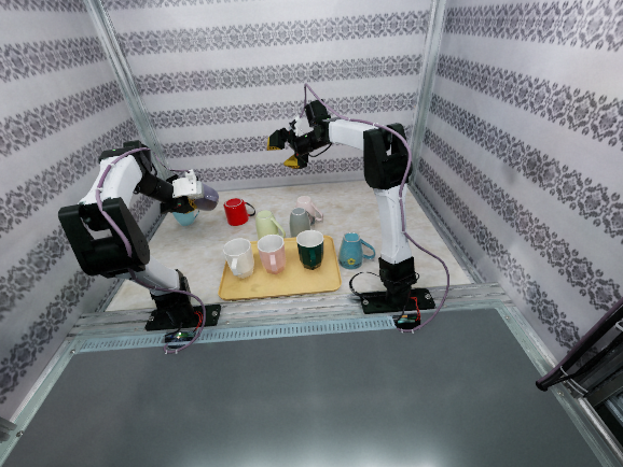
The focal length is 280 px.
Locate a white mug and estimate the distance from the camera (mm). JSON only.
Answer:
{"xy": [243, 257], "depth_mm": 828}

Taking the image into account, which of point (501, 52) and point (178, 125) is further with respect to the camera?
point (178, 125)

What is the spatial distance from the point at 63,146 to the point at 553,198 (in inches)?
50.62

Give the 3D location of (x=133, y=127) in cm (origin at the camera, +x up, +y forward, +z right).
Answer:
(43.3, 116.1, -73.6)

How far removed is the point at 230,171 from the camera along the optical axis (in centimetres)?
136.9

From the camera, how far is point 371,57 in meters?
1.122

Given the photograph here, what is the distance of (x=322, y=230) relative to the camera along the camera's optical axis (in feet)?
3.542

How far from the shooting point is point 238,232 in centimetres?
109.8

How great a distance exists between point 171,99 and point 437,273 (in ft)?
3.993

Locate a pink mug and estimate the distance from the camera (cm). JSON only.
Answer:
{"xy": [271, 243], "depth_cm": 90.2}

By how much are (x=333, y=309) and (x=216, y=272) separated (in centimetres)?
41.6

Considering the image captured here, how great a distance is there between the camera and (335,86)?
3.864 ft

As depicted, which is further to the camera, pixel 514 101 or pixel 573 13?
pixel 514 101

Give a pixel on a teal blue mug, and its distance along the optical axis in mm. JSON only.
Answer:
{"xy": [354, 250], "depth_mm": 863}

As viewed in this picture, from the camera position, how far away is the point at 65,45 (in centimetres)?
85.1

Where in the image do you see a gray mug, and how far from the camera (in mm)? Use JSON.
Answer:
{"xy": [301, 222], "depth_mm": 1001}

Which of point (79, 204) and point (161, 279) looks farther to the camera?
point (161, 279)

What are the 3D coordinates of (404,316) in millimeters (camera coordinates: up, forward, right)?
(-228, 747, 251)

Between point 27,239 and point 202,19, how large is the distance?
0.901 meters

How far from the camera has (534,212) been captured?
68.9 centimetres

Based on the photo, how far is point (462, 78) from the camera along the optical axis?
3.126ft
